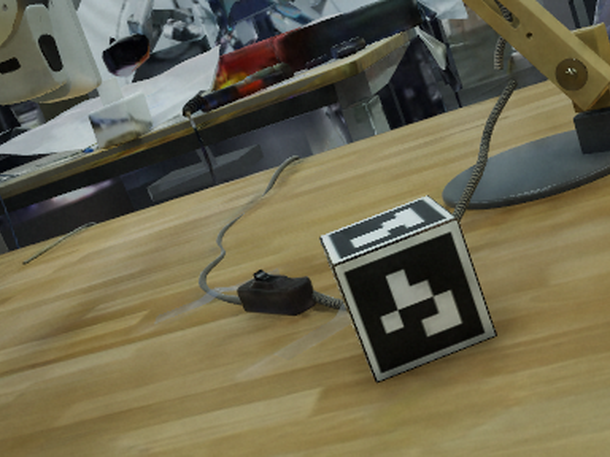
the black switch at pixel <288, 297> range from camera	48.6 cm
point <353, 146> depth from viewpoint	101.0 cm
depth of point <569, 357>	32.3 cm
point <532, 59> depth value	54.8 cm
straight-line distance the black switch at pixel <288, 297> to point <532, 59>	22.5 cm
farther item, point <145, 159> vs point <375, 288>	point <145, 159>
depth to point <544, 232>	47.0 cm
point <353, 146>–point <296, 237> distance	35.5 cm
